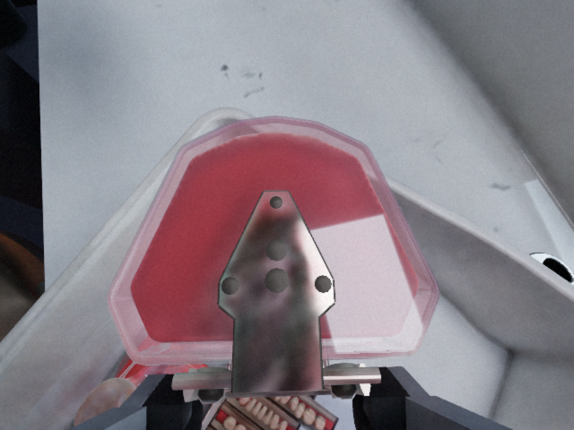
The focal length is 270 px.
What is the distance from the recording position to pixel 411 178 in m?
0.298

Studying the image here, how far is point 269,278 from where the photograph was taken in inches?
2.43

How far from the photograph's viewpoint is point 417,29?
36.6cm

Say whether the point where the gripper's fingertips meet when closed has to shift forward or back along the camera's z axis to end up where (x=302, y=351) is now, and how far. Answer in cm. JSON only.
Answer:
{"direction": "back", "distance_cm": 2.5}

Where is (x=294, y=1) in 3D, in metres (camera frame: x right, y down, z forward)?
(0.011, -0.295, 0.377)

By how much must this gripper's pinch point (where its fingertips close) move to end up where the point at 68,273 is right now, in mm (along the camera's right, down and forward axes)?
(-123, -20, 75)

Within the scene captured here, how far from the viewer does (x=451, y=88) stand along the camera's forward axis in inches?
13.24

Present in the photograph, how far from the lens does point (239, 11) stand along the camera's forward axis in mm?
370

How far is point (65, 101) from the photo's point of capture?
0.320m

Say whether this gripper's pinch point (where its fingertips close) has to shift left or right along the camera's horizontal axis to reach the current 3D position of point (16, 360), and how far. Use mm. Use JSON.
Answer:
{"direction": "left", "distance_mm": 146}

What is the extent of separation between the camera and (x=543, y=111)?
280mm

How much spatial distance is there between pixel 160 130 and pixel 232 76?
110 millimetres

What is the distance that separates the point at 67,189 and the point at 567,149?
1.675 ft

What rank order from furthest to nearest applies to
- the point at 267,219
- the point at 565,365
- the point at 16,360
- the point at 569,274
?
the point at 569,274 > the point at 565,365 > the point at 16,360 > the point at 267,219

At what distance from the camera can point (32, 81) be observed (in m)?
0.462

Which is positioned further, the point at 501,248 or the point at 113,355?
the point at 113,355

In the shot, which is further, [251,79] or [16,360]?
[251,79]

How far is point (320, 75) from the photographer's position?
0.339 meters

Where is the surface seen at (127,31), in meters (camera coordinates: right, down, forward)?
(-0.207, -0.238, 0.355)

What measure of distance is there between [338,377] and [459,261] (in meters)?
0.194

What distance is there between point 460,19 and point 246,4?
272 mm

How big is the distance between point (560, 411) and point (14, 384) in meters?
0.349

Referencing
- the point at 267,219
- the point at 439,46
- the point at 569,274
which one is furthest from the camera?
the point at 439,46

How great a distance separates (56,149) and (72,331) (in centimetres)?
22.6

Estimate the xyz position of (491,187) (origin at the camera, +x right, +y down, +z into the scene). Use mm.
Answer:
(221, -30, 296)

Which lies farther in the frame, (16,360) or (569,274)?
(569,274)

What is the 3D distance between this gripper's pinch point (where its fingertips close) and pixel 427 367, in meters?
0.215
